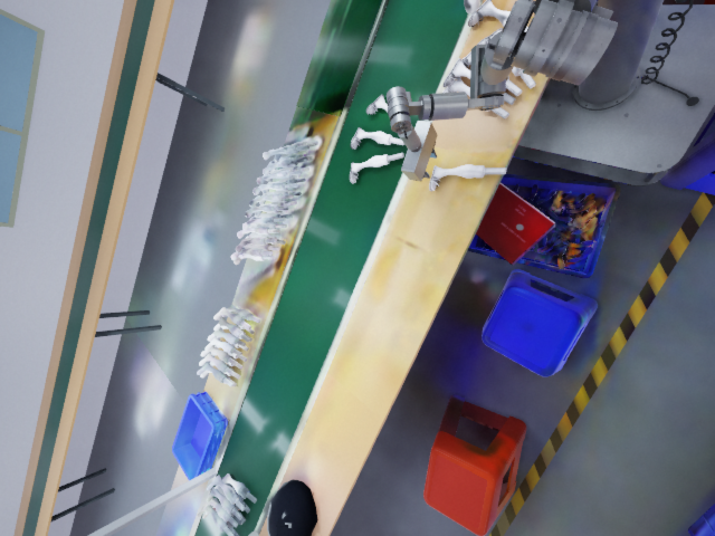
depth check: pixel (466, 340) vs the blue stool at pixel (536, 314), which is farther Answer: Pixel (466, 340).
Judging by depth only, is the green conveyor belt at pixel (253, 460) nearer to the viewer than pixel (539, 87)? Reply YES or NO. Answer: NO.
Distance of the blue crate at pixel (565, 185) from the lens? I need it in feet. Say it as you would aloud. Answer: Five feet.
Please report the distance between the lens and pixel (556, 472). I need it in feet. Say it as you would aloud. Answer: Five feet.
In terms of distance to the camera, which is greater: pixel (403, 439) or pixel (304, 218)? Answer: Pixel (403, 439).
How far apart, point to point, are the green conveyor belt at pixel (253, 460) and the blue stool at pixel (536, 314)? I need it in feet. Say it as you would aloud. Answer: Five feet.
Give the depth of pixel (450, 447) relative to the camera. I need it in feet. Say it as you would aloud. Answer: Four feet.
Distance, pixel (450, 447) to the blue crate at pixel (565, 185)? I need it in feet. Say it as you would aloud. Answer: Four feet.
